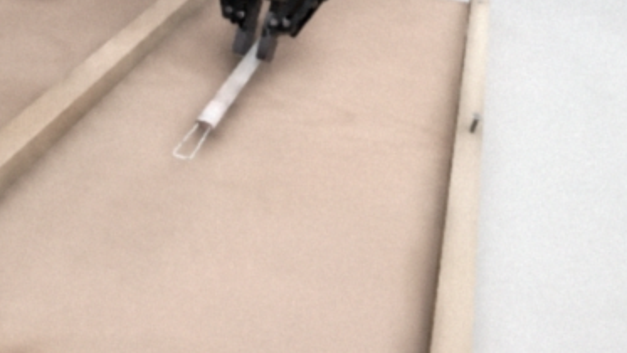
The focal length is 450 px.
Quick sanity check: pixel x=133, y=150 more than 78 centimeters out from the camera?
No

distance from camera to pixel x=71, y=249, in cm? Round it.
28 centimeters

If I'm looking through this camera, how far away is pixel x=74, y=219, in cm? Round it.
29 centimeters

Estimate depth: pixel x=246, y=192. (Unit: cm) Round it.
30 centimeters

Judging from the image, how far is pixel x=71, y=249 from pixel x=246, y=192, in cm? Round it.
9 centimeters

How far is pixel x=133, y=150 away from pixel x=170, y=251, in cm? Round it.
8 centimeters

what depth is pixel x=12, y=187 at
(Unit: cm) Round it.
31 centimeters

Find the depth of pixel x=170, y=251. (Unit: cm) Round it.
28 centimeters

